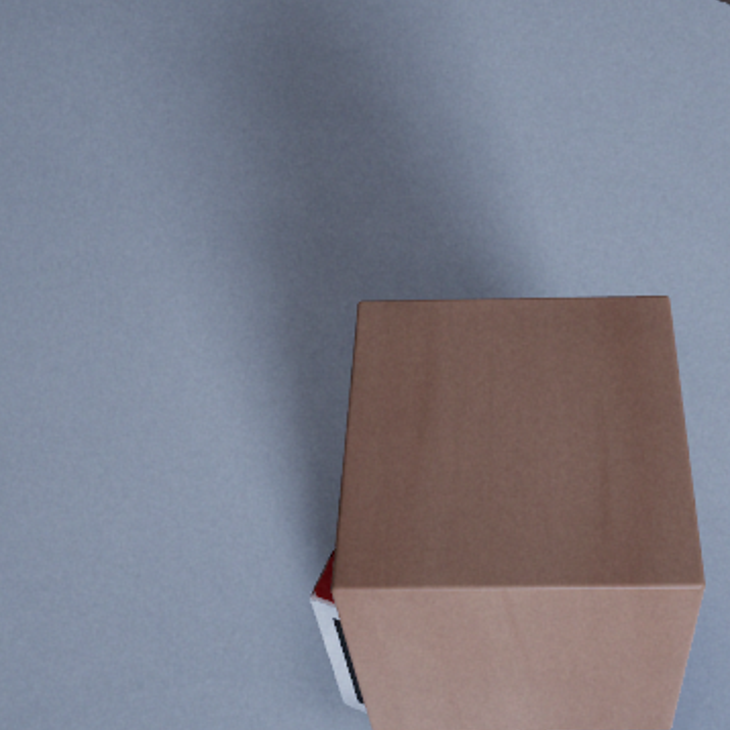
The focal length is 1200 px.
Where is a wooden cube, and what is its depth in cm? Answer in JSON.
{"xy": [518, 494], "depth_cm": 13.0}
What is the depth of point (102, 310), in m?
0.260
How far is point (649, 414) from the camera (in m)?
0.136
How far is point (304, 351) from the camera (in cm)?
25.1
